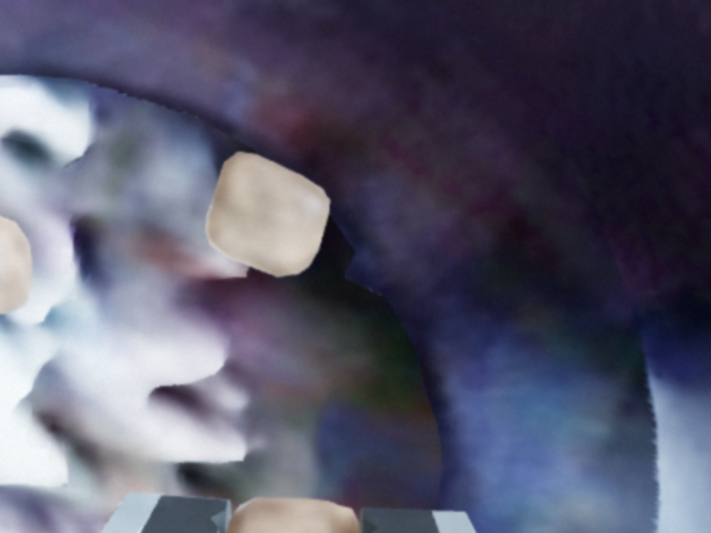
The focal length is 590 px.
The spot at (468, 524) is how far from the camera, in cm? Maybe 8 centimetres.
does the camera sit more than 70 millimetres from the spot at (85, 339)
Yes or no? Yes
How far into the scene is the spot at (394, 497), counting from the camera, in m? Around 0.12 metres.
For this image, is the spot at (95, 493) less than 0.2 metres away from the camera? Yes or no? Yes
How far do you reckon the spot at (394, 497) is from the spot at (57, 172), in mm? Around 91 millimetres, point to point.
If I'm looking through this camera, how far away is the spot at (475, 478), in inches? The camera is 5 inches from the spot at (475, 478).
